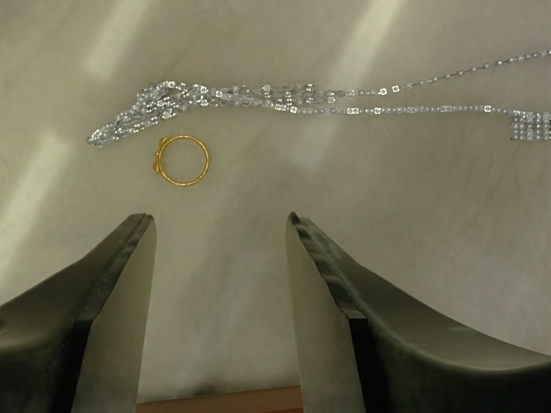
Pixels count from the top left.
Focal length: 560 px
Using depth, how far is the silver chain necklace seen at (516, 119) from the gold ring seen at (161, 144)?
a) 0.138 meters
b) 0.235 meters
a
I'm wondering whether the gold ring seen at (161, 144) is less wide than 0.04 meters.
a) No
b) Yes
b
Along the viewing direction, how far away is the silver chain necklace?
a) 0.419 meters
b) 0.219 meters
b
